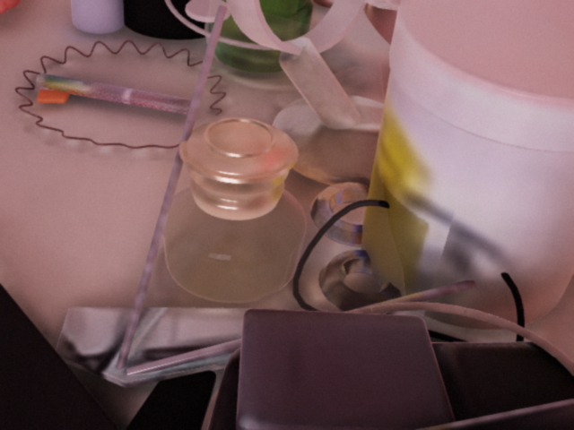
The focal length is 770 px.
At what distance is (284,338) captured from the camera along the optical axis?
0.953 feet

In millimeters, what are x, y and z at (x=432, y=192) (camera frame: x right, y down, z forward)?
(63, -10, 335)

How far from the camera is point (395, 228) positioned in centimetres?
36.4

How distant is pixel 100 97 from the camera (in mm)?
490

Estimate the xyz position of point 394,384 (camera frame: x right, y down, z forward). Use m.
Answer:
(0.039, 0.061, 0.278)

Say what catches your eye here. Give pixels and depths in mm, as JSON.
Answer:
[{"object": "black cable", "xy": [519, 322], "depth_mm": 346}, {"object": "white cable", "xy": [195, 27], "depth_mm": 513}, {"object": "clear container", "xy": [253, 242], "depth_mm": 349}, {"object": "pale cable", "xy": [449, 309], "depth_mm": 322}]

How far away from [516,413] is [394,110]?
148 millimetres

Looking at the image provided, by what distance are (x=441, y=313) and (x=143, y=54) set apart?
29.4 centimetres

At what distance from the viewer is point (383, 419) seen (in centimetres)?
26.6

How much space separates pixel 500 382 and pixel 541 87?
119mm

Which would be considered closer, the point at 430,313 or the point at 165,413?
the point at 165,413

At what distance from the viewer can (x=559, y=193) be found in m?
0.318

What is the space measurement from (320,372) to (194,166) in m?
0.107

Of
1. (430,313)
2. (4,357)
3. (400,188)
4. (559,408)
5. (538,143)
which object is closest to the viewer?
(559,408)

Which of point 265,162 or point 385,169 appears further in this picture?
point 385,169

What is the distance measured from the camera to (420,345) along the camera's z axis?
294 mm

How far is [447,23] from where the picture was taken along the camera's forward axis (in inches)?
12.83

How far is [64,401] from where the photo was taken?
0.312m
